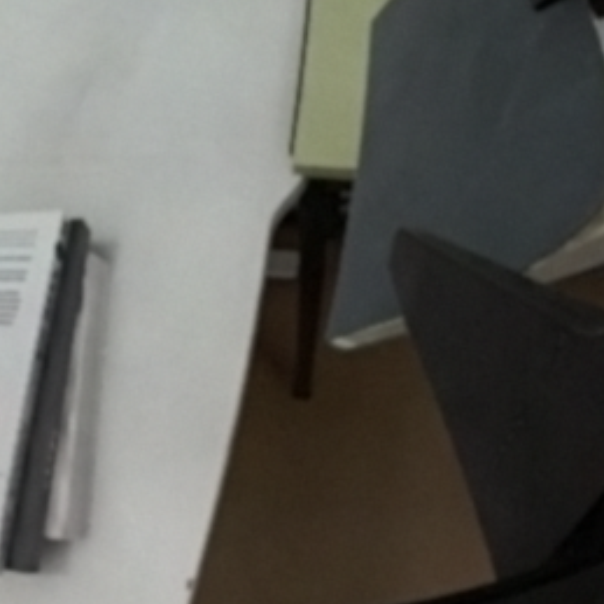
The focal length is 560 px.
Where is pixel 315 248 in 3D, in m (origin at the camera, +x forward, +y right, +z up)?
(0.595, 0.015, 0.056)

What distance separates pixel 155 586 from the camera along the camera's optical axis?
320mm

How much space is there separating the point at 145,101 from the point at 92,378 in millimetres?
275

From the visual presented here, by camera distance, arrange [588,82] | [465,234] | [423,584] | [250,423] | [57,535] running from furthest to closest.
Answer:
[250,423]
[423,584]
[57,535]
[465,234]
[588,82]

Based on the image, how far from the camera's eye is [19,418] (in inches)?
12.12

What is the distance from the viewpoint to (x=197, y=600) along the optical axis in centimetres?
92.9

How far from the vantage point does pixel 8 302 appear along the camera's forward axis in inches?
13.36

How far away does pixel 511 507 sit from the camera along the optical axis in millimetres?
87

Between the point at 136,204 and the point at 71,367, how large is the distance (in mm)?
153

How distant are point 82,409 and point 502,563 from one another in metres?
0.321

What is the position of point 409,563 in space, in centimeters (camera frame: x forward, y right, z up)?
(95.8, 21.9, -47.4)

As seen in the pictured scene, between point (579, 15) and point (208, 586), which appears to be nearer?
point (579, 15)

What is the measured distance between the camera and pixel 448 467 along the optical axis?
102.9cm

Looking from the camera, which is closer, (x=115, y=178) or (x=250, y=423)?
(x=115, y=178)

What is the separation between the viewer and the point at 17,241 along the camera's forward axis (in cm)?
35.9

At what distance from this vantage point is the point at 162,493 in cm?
34.6

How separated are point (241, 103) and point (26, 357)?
0.971ft
